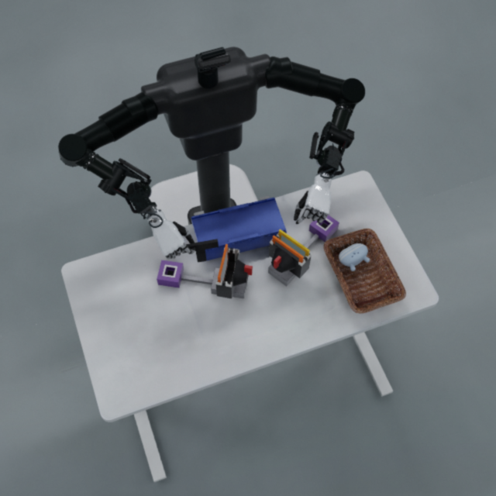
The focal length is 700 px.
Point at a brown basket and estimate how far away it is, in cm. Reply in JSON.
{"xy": [373, 265], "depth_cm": 246.4}
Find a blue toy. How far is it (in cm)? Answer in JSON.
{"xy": [355, 251], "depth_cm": 242.3}
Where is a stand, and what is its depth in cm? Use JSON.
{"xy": [281, 262], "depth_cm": 232.5}
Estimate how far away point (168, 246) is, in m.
2.14
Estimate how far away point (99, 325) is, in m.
2.36
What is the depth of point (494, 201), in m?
3.54
